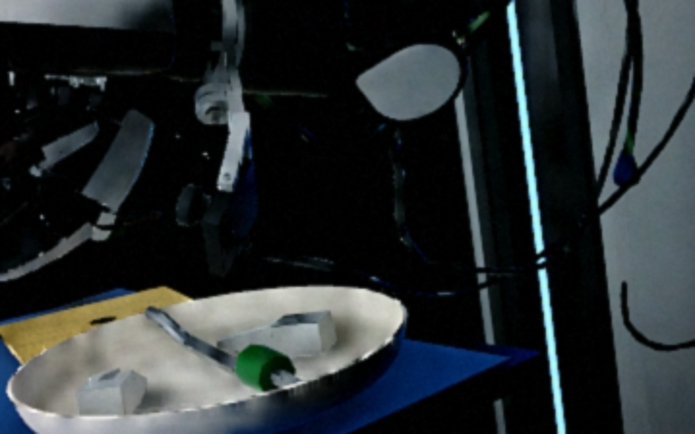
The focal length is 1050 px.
Prompt: Is the grey u-shaped block at 281,338 less than 20 centimetres away from where the picture was taken? (Y/N)
Response: N

Prompt: Work out how far the surface at 345,411 is from the camera's viewpoint. Reply in plain English.
Response: 48.0 centimetres from the camera.

Prompt: Tell me if the surface at 39,93 is farther away than the bent rod at 254,361. (Y/N)
Response: Y

Prompt: Give me the depth of the surface at 341,99. Reply in plain English.
Response: The depth is 52.1 centimetres.

Prompt: How far is the surface at 423,413 from the grey u-shaped block at 281,338? Reply in plain English.
Response: roughly 11.1 centimetres

Prompt: Is the surface at 455,415 or the surface at 543,351 the nearer one? Reply in plain English.
Response: Looks like the surface at 455,415.

Prompt: the camera and the surface at 684,425 less than 70 centimetres apart? (Y/N)
Response: N

Prompt: What's the distance from my viewpoint to the surface at 423,413? Reply in plain English.
Response: I'd estimate 47.1 centimetres.

